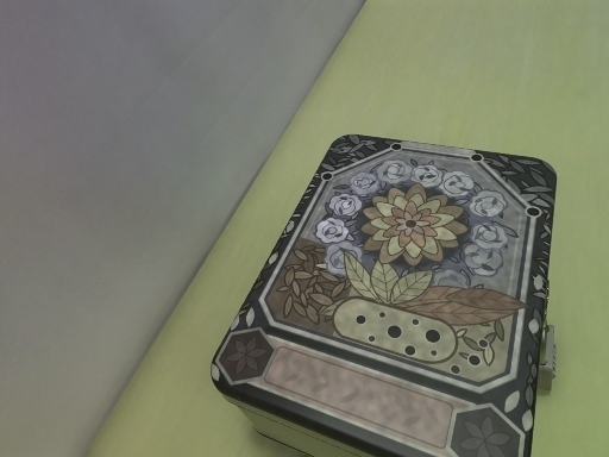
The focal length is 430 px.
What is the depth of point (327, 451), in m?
0.192
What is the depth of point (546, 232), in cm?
20.1
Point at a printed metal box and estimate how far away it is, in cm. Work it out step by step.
Location: (454, 292)
Opposite edges: (253, 284), (545, 322)
Span in pixels = sqrt((545 - 253)**2 + (322 - 284)**2) = 294 px
True span ~ 12.7 cm
Distance = focal length * true span / span in pixels = 430 * 12.7 / 294 = 18.6 cm
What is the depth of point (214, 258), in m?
0.313
